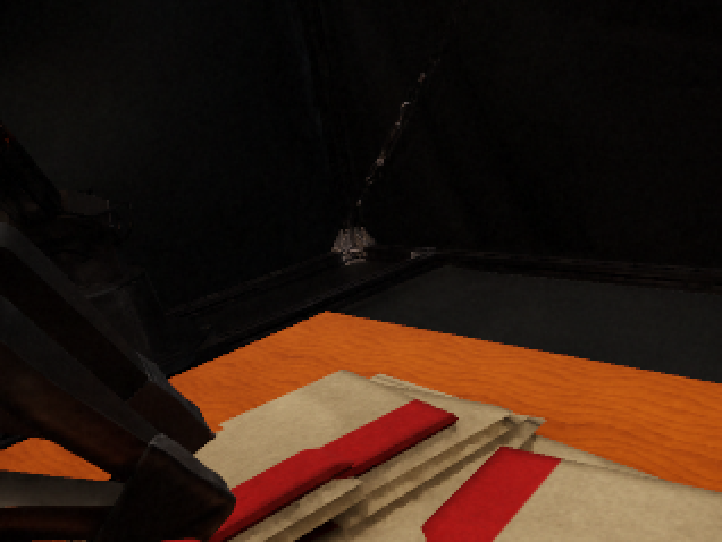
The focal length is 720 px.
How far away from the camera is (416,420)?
26.2 centimetres

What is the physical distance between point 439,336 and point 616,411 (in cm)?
13.9

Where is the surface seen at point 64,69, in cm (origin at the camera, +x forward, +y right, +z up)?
(86.7, -34.9, 23.7)

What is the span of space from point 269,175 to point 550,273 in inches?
15.84

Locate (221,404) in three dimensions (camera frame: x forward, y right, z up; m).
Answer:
(0.381, -0.074, -0.071)

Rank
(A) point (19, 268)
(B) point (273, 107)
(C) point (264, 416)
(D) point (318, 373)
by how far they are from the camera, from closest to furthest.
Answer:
(A) point (19, 268)
(C) point (264, 416)
(D) point (318, 373)
(B) point (273, 107)

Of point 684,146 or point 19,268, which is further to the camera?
point 684,146

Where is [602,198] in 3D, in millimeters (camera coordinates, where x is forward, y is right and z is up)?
(752, 253, 75)

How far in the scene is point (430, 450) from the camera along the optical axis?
0.821 feet

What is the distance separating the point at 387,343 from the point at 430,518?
0.662ft

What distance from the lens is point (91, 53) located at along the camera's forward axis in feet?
2.84

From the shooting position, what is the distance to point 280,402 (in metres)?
0.30

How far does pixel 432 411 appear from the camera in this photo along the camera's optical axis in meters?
0.27

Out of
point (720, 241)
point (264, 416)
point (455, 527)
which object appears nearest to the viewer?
point (455, 527)

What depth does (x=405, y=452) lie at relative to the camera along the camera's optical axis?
25.0 cm

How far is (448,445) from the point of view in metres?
0.25

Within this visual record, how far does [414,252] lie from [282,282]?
18.3cm

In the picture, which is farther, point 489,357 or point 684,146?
point 684,146

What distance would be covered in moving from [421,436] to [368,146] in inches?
30.92

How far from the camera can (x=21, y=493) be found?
0.487ft

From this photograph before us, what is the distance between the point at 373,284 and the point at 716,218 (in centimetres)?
38.0

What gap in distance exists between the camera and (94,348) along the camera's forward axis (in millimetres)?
187

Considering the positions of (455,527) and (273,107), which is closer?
(455,527)
